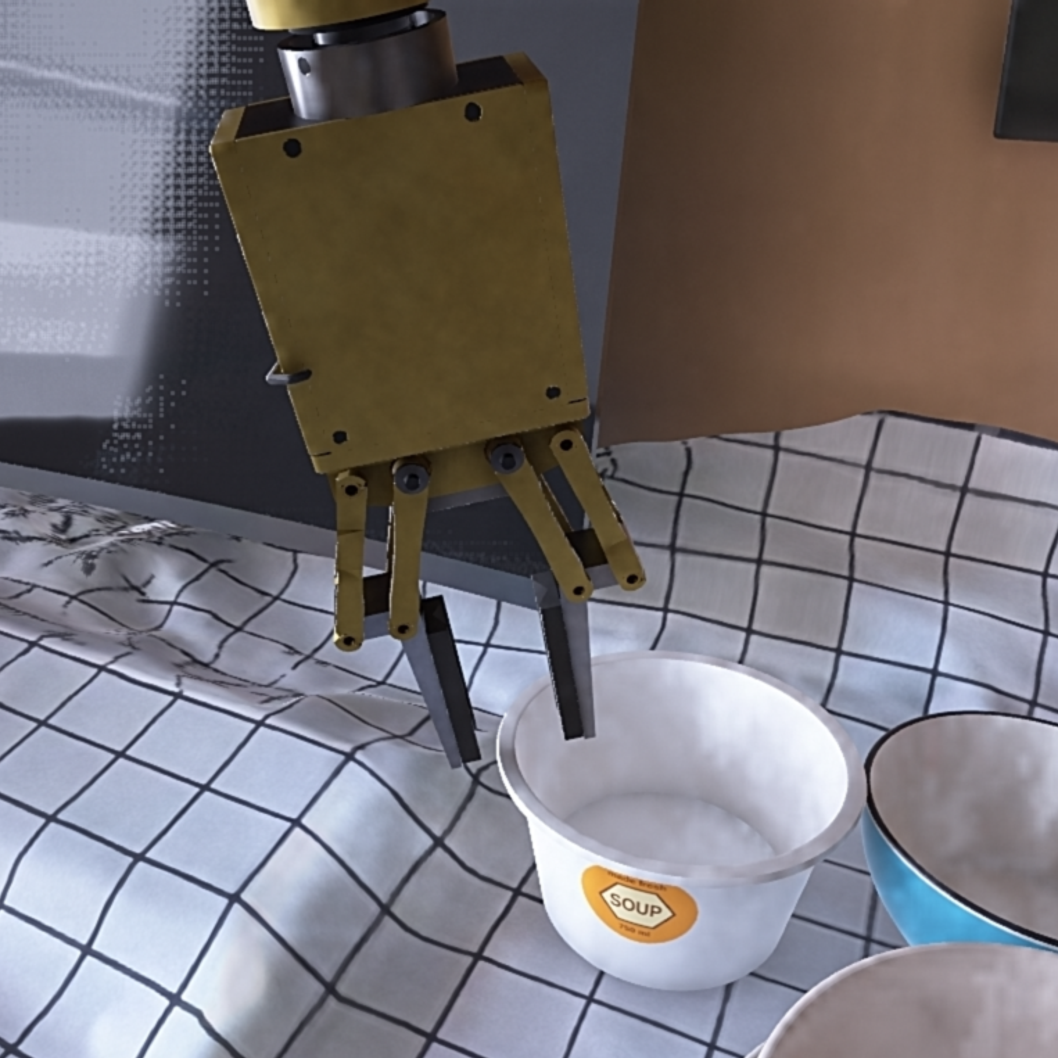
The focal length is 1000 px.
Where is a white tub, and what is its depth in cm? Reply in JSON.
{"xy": [741, 824], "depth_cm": 46.1}
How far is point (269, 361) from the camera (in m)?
0.512
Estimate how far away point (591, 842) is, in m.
0.352
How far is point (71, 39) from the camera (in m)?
0.507
